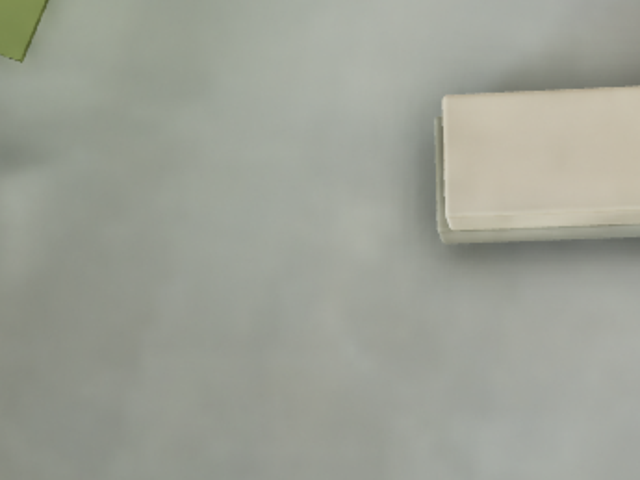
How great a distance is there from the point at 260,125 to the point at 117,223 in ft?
0.12

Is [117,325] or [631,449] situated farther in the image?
[117,325]

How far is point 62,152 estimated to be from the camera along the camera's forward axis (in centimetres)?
32.1

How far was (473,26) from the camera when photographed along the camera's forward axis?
312 millimetres

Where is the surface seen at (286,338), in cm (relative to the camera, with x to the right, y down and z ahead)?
(-0.7, 2.1, 30.6)

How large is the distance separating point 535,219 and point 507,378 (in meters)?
0.04

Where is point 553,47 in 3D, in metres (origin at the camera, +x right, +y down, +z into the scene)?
(0.051, -0.042, 0.309)

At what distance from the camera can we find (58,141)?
0.32 metres

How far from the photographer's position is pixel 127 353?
31.1 centimetres

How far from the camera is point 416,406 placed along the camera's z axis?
29.9 centimetres

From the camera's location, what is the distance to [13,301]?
317 millimetres

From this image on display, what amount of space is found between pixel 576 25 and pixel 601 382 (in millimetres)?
78

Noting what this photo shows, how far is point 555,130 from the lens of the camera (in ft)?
0.91

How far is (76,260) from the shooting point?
12.46 inches

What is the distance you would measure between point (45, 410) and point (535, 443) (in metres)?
0.10

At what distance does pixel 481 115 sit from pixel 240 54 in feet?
0.22

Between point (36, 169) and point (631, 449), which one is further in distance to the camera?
point (36, 169)

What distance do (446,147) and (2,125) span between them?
0.348 ft

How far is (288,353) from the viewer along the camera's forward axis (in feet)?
1.00

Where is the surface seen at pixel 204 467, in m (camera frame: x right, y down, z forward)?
(-0.024, 0.048, 0.304)

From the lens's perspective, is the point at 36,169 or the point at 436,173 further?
the point at 36,169
